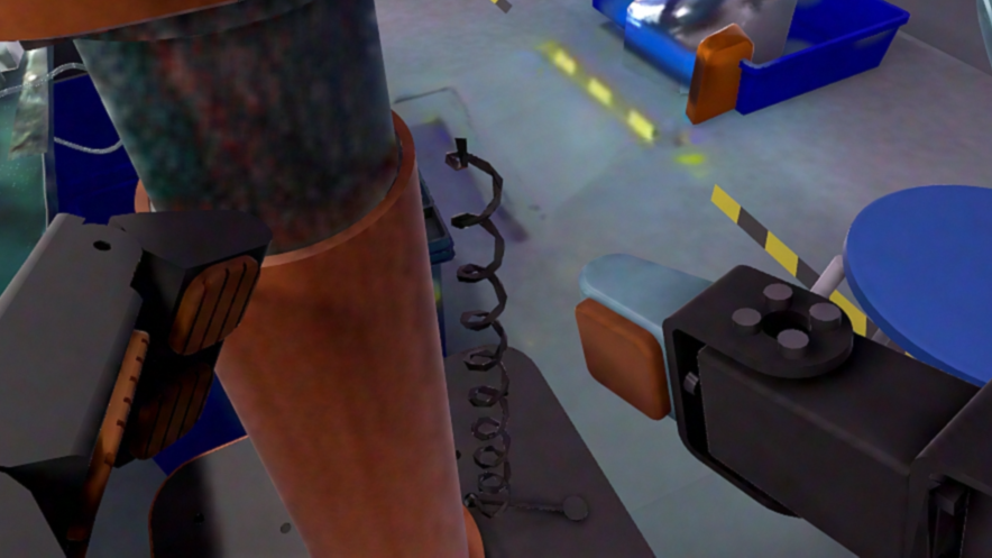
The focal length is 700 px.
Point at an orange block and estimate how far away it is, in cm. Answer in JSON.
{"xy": [708, 65], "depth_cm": 164.8}
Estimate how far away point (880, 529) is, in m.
0.09
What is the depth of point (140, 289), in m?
0.11
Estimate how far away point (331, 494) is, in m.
0.49
